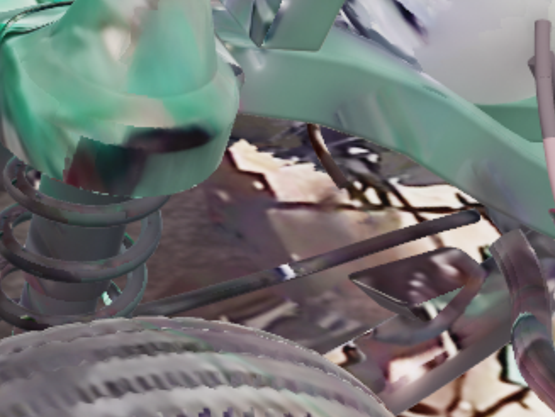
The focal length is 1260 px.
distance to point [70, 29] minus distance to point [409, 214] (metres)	-0.9
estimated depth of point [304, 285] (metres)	1.3
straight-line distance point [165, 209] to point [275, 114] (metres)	0.6
